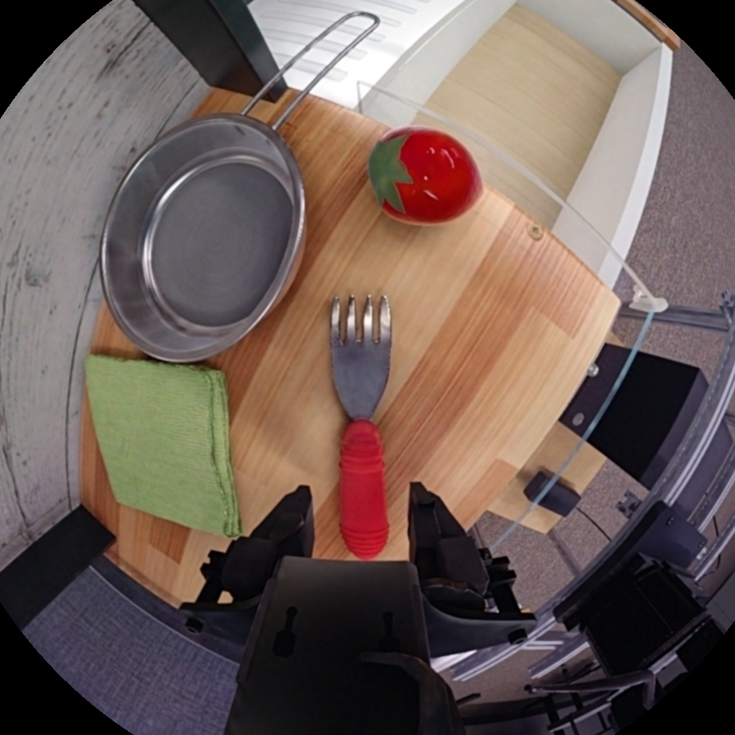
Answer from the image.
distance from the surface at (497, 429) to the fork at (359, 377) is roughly 6.9 centimeters
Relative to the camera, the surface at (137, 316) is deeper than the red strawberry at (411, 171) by 2.8 centimeters.
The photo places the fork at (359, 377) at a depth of 12.8 centimeters.
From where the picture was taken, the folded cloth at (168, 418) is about 13.1 centimeters away.
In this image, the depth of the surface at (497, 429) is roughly 13.4 centimeters.
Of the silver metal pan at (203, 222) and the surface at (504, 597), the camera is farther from the silver metal pan at (203, 222).
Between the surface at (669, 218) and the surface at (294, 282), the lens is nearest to the surface at (294, 282).
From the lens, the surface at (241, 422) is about 13.8 centimeters away.
